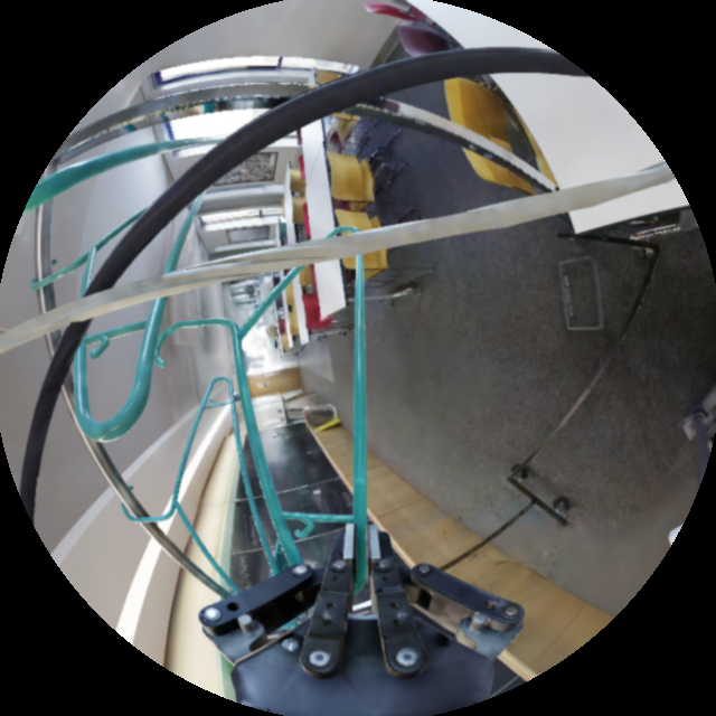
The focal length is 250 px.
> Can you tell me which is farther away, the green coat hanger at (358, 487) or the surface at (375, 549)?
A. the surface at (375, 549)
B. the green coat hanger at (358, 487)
B. the green coat hanger at (358, 487)
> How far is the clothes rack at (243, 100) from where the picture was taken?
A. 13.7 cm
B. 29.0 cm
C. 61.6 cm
A. 13.7 cm
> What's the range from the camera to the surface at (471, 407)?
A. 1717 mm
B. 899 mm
A. 1717 mm
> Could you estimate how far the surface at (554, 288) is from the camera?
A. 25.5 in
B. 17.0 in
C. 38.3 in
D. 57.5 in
C. 38.3 in
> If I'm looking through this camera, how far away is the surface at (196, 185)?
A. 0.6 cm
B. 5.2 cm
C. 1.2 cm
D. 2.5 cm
D. 2.5 cm
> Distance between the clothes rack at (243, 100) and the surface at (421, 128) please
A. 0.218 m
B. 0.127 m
A. 0.218 m
